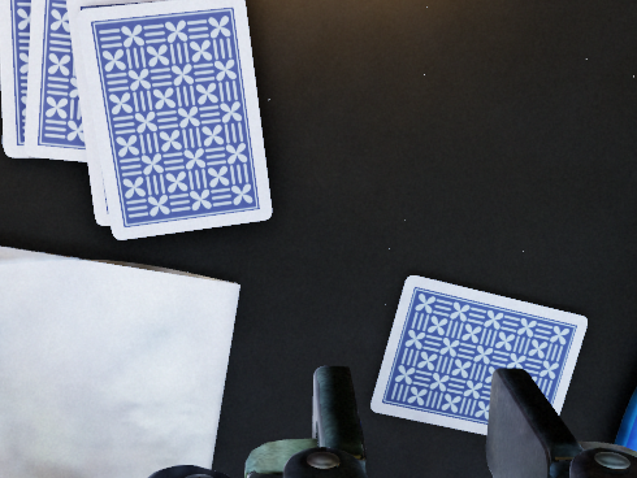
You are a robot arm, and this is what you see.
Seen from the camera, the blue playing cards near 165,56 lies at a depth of 31.2 cm.
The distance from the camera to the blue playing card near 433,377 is 36.0 cm.
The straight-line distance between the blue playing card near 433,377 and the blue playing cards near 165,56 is 17.7 cm.
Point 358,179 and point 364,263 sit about 3.6 cm from each other.
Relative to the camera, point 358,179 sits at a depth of 34.3 cm.
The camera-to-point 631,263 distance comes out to 36.9 cm.
